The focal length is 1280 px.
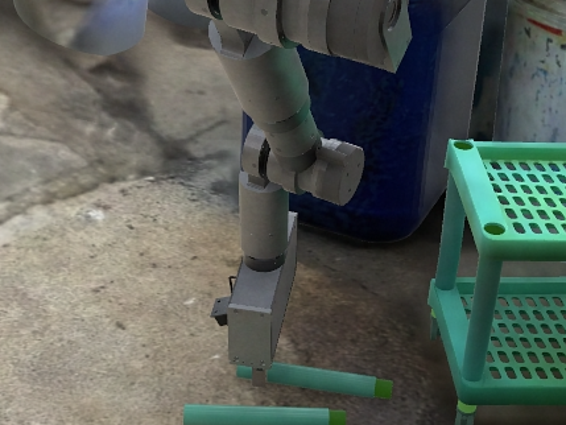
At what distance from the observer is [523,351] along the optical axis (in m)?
1.386

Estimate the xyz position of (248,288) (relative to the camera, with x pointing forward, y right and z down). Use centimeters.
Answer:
(126.5, -3.4, 7.5)

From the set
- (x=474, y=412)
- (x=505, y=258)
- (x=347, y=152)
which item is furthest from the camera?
(x=474, y=412)

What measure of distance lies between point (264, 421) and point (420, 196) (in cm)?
42.7

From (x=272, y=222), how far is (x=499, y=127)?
52.7 cm

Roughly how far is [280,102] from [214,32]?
0.282 ft

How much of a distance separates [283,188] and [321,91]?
37.2cm

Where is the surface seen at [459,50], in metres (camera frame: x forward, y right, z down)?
(1.621, 0.222, -0.203)

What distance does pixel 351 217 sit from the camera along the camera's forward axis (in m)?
1.631

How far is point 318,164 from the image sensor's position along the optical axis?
115.5 cm

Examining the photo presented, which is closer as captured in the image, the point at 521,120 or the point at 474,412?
the point at 474,412

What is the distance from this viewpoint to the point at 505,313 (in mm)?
1490

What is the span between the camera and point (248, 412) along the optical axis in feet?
4.381

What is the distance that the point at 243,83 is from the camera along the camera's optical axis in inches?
39.63

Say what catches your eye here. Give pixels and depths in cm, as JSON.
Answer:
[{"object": "green leg", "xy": [323, 417], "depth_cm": 133.7}]

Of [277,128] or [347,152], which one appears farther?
[347,152]

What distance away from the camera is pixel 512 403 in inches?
52.04

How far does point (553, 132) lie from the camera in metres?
1.565
